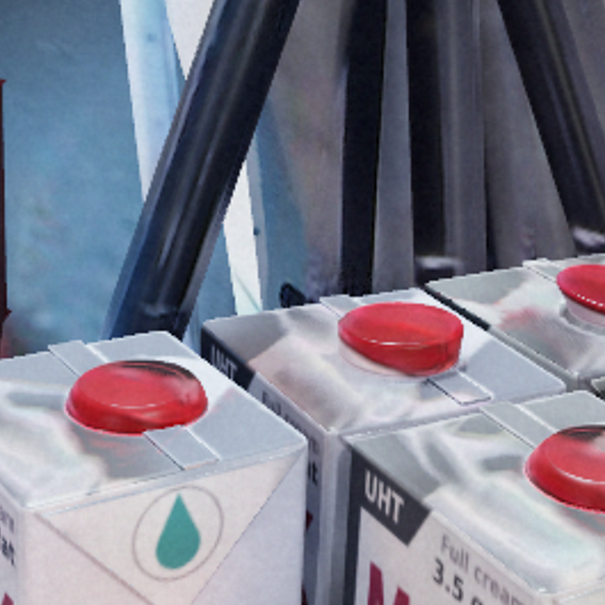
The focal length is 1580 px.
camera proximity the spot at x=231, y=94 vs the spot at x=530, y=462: The spot at x=530, y=462.
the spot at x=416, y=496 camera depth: 0.338 m.
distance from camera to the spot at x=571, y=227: 0.569 m.
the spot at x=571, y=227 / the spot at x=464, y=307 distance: 0.141 m.
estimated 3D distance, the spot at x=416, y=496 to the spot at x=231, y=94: 0.262 m.
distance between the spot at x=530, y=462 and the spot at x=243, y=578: 0.071 m.
